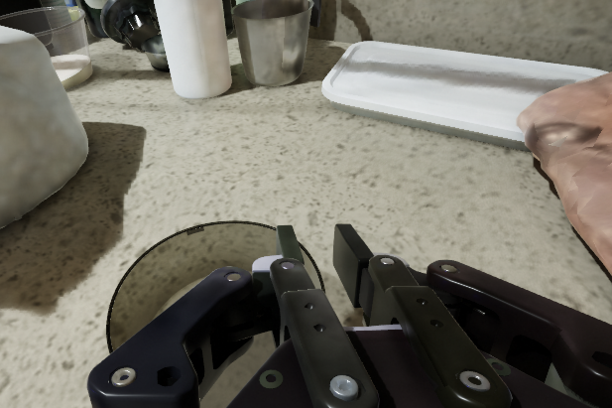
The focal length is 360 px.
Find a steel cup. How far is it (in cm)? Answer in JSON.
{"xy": [279, 50], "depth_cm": 40.6}
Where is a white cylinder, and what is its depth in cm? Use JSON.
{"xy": [197, 69], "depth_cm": 40.3}
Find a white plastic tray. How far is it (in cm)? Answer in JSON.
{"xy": [409, 89], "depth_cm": 36.6}
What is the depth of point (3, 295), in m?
0.237
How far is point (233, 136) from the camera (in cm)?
36.3
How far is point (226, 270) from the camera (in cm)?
12.1
